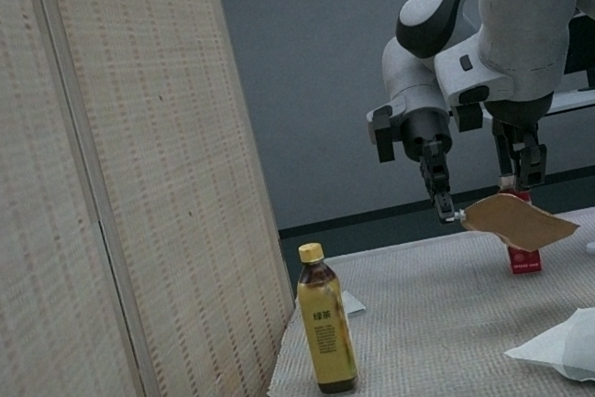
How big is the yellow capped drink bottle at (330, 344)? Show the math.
True size ≈ 18.4 cm
Edge pixels: (313, 262), (341, 393)
Apparent size = sqrt((341 - 313)^2 + (393 - 262)^2) = 134 px
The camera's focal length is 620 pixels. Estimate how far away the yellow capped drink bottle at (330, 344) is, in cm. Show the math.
Depth = focal length * true size / apparent size = 620 * 18.4 / 134 = 85.1 cm
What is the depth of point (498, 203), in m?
0.845
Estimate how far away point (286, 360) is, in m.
1.008
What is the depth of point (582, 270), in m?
1.107
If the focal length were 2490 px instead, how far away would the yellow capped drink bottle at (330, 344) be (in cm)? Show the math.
Depth = focal length * true size / apparent size = 2490 * 18.4 / 134 = 341.9 cm
